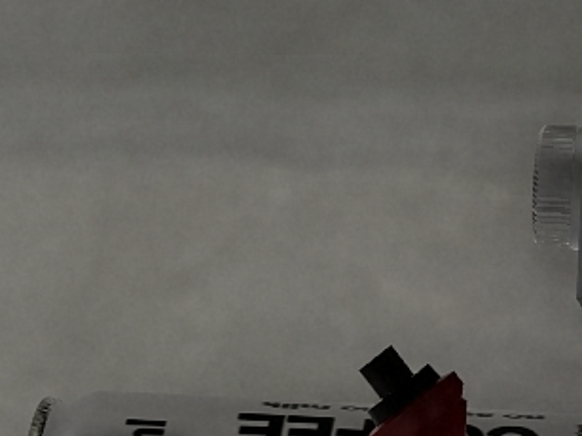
Does point [80, 349] sit beyond the 0.54m mark from the camera? Return a boolean.

True

I'd like to know the distance between point [80, 349] and point [459, 80]. I need it in metres.

0.107m.

distance camera point [527, 67]
I need it in metres.

0.973m.

Depth check: which is nearer the camera, point [315, 334] or point [380, 419]?

Point [380, 419].

Tell me the distance from the viewpoint to point [31, 404]. I need it in metres.

0.947m.

How far is point [315, 334] from point [527, 67]? I need it in metres.

0.080m.

